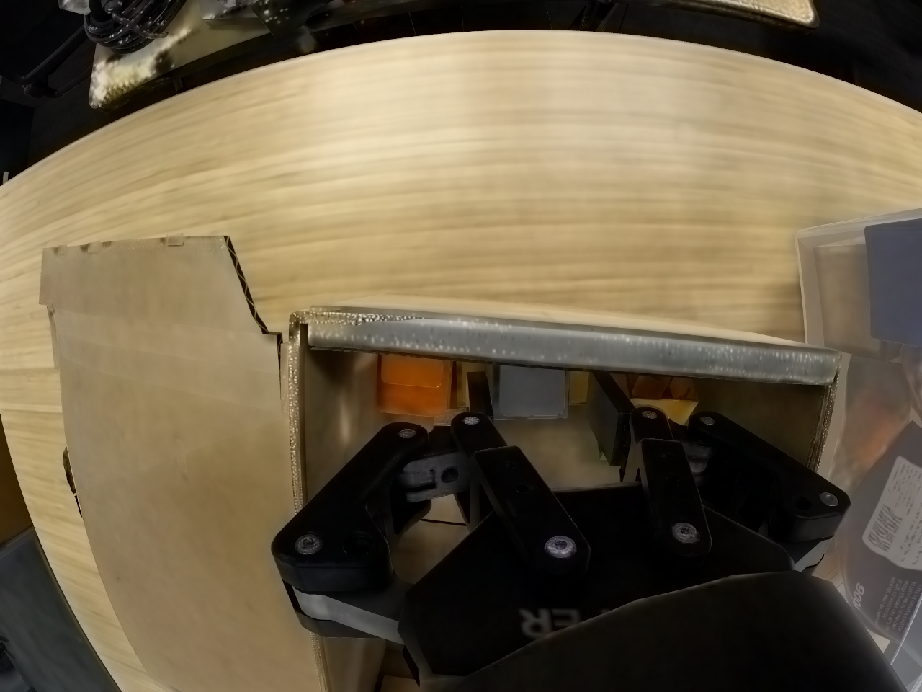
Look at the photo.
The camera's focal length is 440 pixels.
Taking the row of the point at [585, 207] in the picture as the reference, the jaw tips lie below it.
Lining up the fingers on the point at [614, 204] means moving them 45 millimetres right and 74 millimetres up.
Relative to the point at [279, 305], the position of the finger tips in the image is lower.
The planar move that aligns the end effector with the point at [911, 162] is 297 millimetres right and 142 millimetres up.
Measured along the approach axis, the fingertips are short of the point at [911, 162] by 51 millimetres.
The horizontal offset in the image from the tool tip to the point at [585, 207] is 30 millimetres right.
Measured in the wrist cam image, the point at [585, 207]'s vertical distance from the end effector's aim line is 72 millimetres up.
